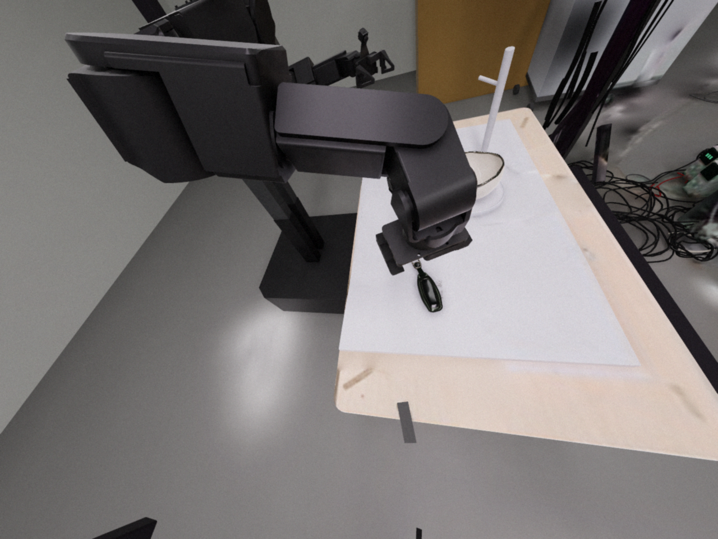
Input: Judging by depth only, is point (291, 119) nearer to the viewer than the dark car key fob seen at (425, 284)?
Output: Yes
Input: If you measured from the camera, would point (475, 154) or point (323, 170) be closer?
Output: Point (323, 170)
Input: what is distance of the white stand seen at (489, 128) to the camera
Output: 58.8 centimetres
